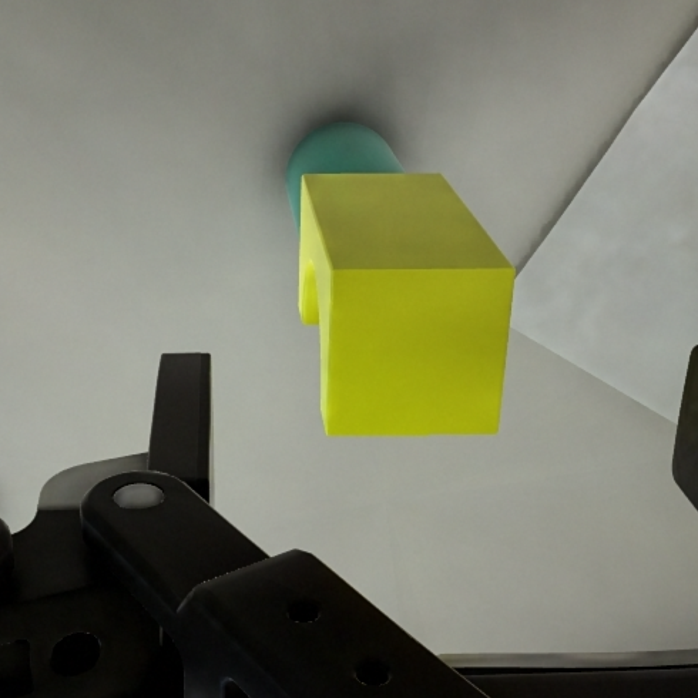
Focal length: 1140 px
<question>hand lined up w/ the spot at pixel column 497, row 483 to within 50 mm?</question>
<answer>no</answer>
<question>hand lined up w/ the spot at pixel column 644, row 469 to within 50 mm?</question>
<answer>no</answer>
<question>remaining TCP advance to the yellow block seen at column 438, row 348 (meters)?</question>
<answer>0.016 m along the approach axis.</answer>
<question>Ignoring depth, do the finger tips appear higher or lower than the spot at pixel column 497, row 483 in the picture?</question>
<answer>The finger tips are higher in the picture.</answer>
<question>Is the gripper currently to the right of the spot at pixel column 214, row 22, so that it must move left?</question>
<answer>yes</answer>
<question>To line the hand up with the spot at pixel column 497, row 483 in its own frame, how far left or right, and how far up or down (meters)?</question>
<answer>The gripper should go 0.050 m right and 0.092 m down.</answer>
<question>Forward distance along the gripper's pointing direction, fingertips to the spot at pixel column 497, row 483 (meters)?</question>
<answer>Roughly 0.137 m.</answer>
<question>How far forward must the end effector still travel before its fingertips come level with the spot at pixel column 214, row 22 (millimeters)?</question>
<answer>136 mm forward.</answer>
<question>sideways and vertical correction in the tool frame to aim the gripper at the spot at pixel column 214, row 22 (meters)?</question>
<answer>It's 0.031 m left and 0.037 m up.</answer>
